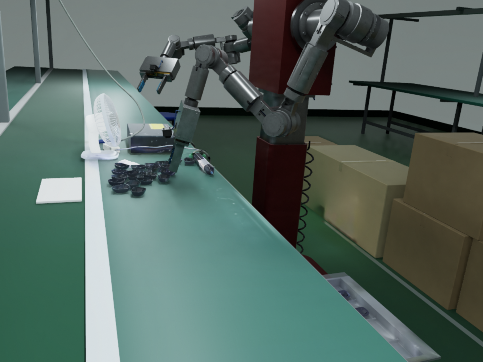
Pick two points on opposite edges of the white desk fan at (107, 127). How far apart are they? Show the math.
True size ~ 10.4 cm
Endpoints: (86, 125), (120, 129)
Size in pixels = sqrt((120 - 86)**2 + (129 - 125)**2) = 34 px
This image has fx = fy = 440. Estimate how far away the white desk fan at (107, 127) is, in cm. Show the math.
Distance = focal length * true size / size in pixels = 440 * 10.4 / 34 = 134.6 cm
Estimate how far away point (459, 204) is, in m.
2.039
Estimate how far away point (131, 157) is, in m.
1.498
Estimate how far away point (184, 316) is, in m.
0.650
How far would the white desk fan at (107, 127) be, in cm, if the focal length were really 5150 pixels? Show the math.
Distance = focal length * true size / size in pixels = 5150 * 10.4 / 34 = 1575.3 cm
